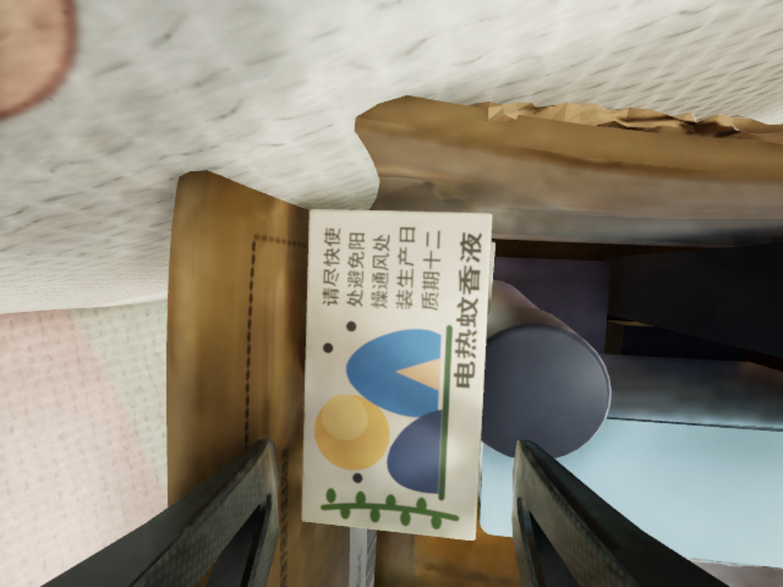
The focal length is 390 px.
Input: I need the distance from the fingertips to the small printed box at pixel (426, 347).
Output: The small printed box at pixel (426, 347) is 2.9 cm away.
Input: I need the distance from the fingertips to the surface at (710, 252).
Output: The surface at (710, 252) is 14.3 cm away.
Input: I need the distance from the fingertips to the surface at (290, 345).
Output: The surface at (290, 345) is 4.5 cm away.
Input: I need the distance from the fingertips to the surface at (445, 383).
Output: The surface at (445, 383) is 2.3 cm away.
